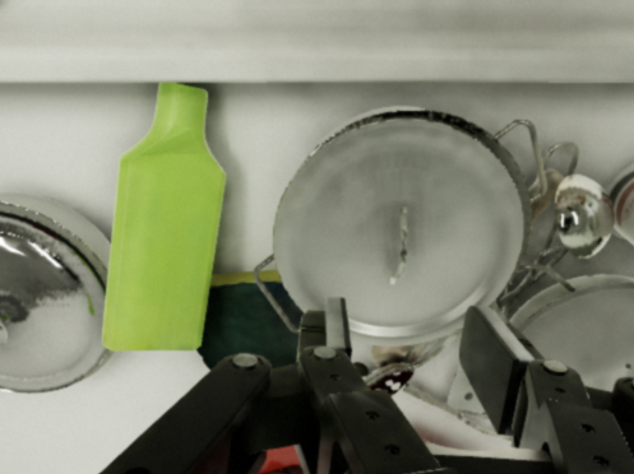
How far left/right, up/down and in/out from the fingertips is the steel pot seen at (385, 114)?
=> 0.3 centimetres left, 6.8 centimetres up, 3.6 centimetres forward.
Side of the shiny silver utensil seen at (575, 227) with respect to the end effector: left or right?
=> Right.
Please state the horizontal and vertical adjustment that aligns the gripper's axis with point (232, 19).
=> 6.0 centimetres left, 10.2 centimetres up.
How far into the scene is the shiny silver utensil seen at (575, 227), counting from the camera?
=> About 21.5 centimetres.
If the end effector wanted to touch point (538, 14), how should it shift along each of its own axes?
=> 5.8 centimetres right, 10.4 centimetres up, 6.1 centimetres forward.
Need depth of point (232, 19) from the camera.
=> About 19.7 centimetres.
